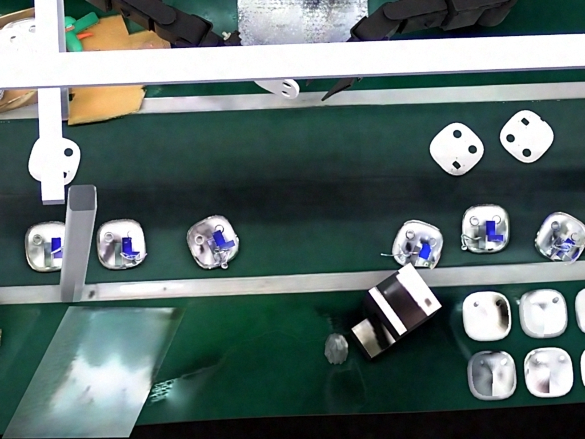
Looking at the white shell at (492, 376), how wide is it? Reply in plain English.
About 0.11 m across.

For this image, determine the depth of the black box-shaped machine. Reply in plain English.
Estimated at 4.48 m.

How far is the white shell at (492, 376) from where the picture was taken? Reply in plain English.
It's roughly 4.59 m from the lens.

